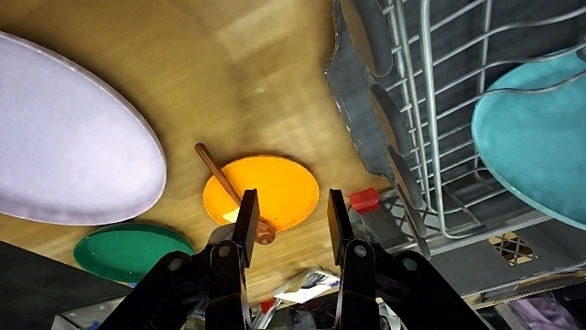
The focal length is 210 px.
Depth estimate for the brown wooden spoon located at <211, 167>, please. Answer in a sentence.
The estimated depth of the brown wooden spoon located at <211, 167> from the camera is 262mm.

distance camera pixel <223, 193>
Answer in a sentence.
Measured from the camera, pixel <223, 193> is 316mm away.

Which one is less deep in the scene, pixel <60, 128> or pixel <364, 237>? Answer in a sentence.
Between pixel <60, 128> and pixel <364, 237>, the one closer to the camera is pixel <364, 237>.

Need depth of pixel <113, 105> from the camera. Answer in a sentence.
Pixel <113, 105> sits 217mm from the camera.

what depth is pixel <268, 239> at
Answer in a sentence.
Pixel <268, 239> lies at roughly 388mm from the camera.

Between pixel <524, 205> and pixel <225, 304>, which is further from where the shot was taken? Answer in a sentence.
Measured from the camera, the farther of pixel <225, 304> and pixel <524, 205> is pixel <524, 205>.

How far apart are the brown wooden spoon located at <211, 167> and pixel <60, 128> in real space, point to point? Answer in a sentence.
The vector from the brown wooden spoon located at <211, 167> to pixel <60, 128> has a length of 158mm.

